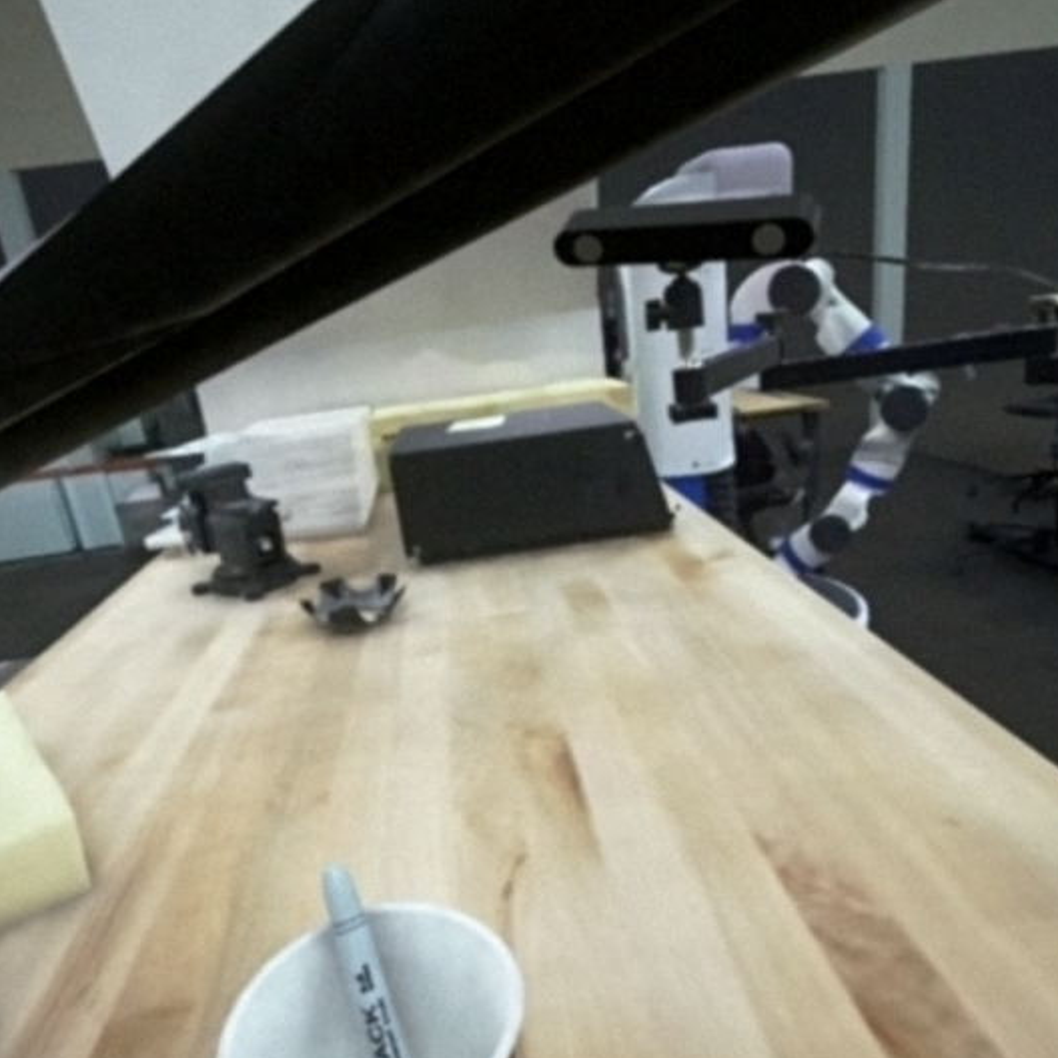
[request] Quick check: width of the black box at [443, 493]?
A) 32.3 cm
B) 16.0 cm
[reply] A
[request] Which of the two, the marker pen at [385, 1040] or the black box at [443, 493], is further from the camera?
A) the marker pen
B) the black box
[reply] B
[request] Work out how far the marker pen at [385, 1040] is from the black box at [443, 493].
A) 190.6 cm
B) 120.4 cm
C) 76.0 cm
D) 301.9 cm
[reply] C
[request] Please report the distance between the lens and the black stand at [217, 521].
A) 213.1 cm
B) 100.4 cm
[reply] B
